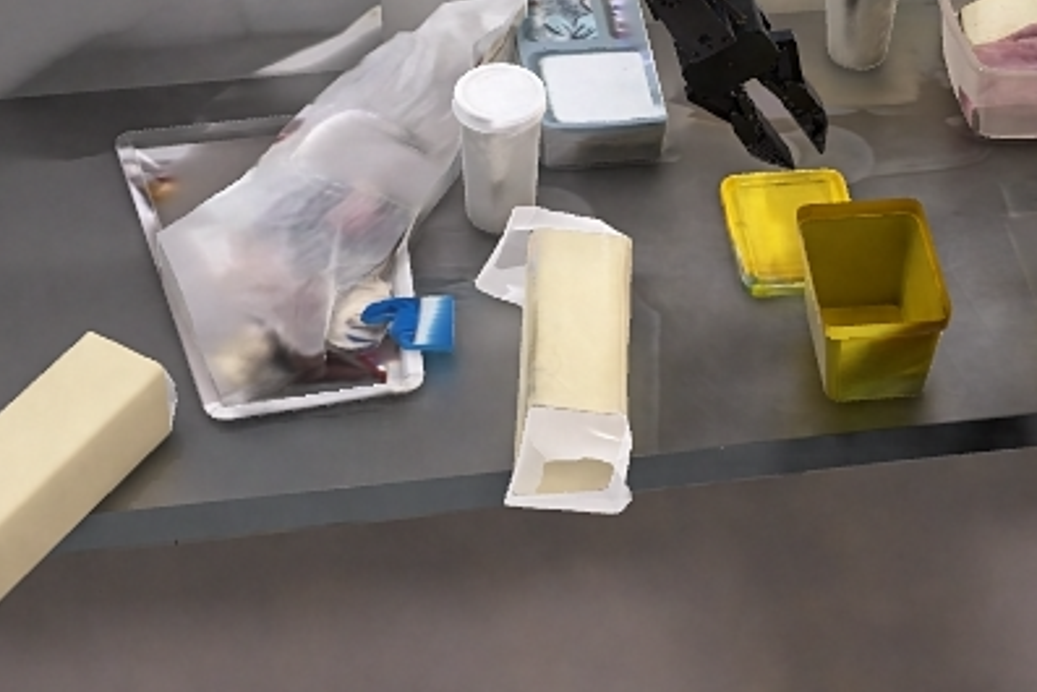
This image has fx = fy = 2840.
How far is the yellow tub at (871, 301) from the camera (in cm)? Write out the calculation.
Actual size ≈ 17.2 cm
Opposite edges: (866, 201), (890, 396)
Size in the image = √((890 - 866)² + (396 - 201)²) = 196 px
Distance = focal length · actual size / size in the image = 2840 · 17.2 / 196 = 249.2 cm
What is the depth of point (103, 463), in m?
2.26
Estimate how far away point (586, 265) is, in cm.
241.2
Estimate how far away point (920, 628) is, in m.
3.01
